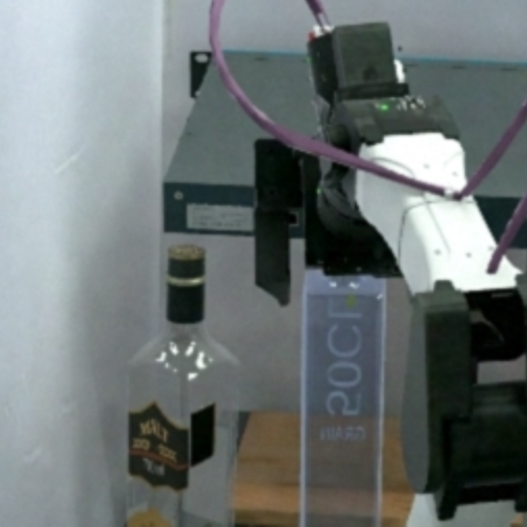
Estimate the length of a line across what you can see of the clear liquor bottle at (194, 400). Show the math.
Actual span ≈ 8.1 cm
Edges: (128, 399), (238, 402)
Span in pixels = sqrt((238 - 128)^2 + (402 - 399)^2) = 110 px
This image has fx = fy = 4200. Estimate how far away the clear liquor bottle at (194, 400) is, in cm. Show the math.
Distance = focal length * actual span / span in pixels = 4200 * 8.1 / 110 = 309.3 cm
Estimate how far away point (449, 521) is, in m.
2.597
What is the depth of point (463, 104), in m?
3.329
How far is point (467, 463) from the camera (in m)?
2.547
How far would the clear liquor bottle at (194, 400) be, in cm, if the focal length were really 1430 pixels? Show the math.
Distance = focal length * actual span / span in pixels = 1430 * 8.1 / 110 = 105.3 cm
